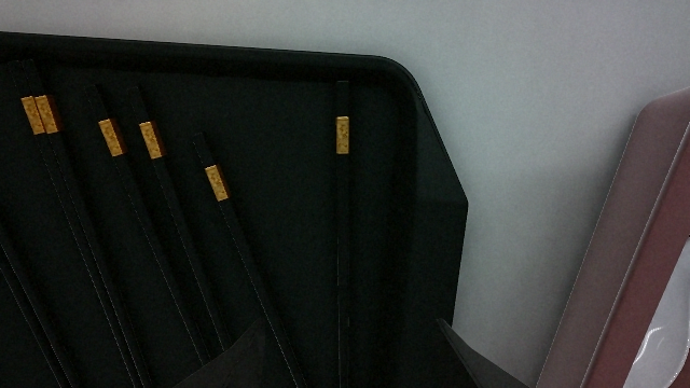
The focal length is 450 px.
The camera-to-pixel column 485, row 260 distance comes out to 264 mm.
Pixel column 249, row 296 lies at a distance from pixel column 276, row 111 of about 111 mm.
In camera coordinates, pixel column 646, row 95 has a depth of 239 mm.
